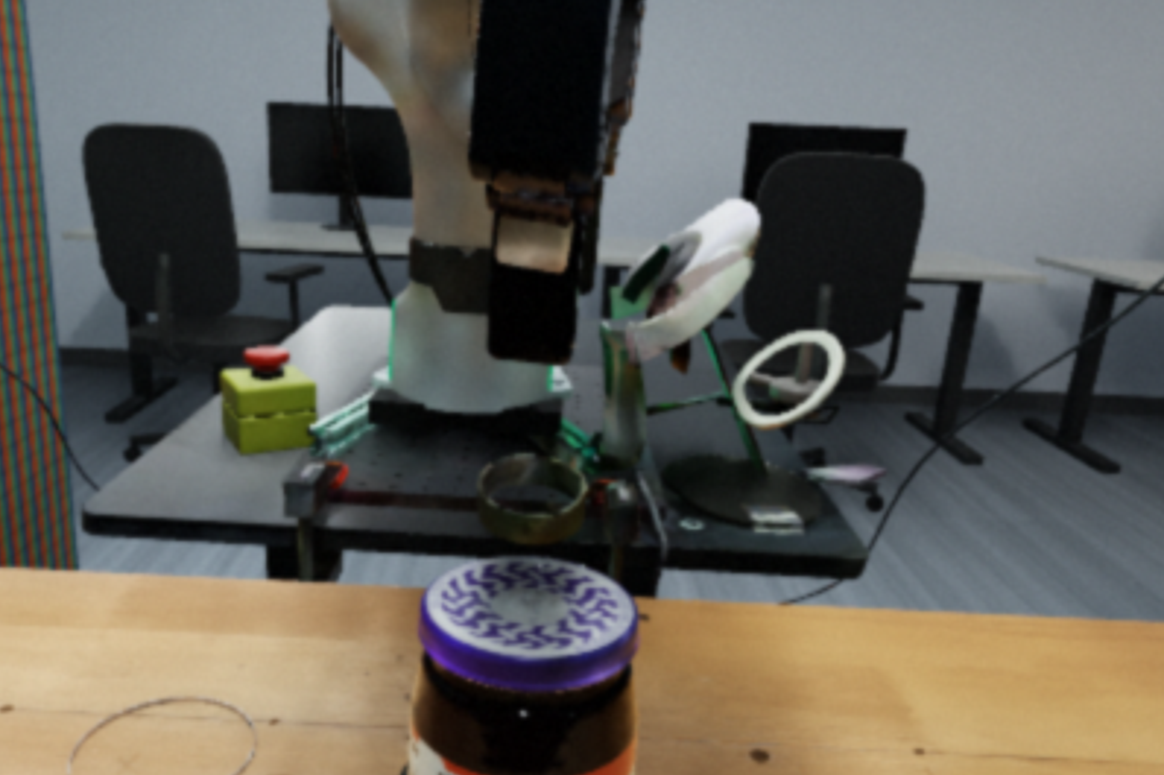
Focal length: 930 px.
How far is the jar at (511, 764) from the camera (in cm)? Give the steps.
Physical size: about 6.7 cm
Edge pixels: (409, 759), (633, 772)
Apparent size = sqrt((633 - 409)^2 + (772 - 759)^2) = 224 px
Distance from the camera = focal length * physical size / apparent size = 930 * 6.7 / 224 = 27.8 cm
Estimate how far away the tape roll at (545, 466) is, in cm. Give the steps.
Physical size: about 8.6 cm
Edge pixels: (480, 475), (581, 523)
Apparent size = sqrt((581 - 480)^2 + (523 - 475)^2) = 112 px
Distance from the camera = focal length * physical size / apparent size = 930 * 8.6 / 112 = 71.4 cm
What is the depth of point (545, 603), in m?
0.284
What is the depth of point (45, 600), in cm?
54.3
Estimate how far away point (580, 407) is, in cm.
97.9
